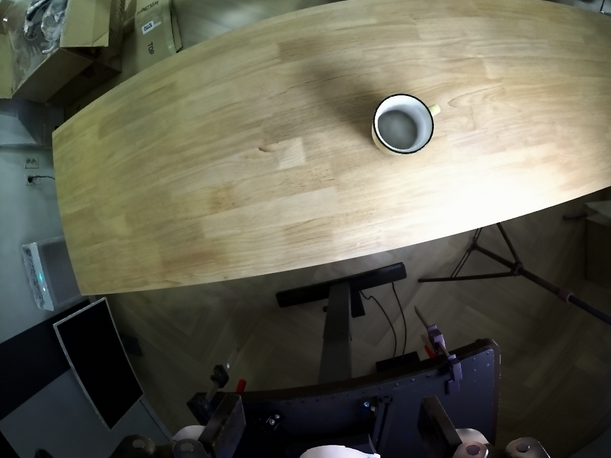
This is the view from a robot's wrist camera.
> To grab pixel <391, 400>, do I steer left or right?
right
> Is pixel <255, 249> left or right of the gripper, and by how much? [centimetres] Roughly is fine. Positive means left.
15
> Would a 20 centimetres advance of the TCP along its approach vector fall short of pixel <357, 219>?
Yes.
> Robot, how far forward along the gripper's pointing direction is pixel <255, 249> from your fingertips? [centimetres] Roughly is fine.
40
> Based on this wrist cam shot, is pixel <357, 219> left of where the TCP is now?
No.
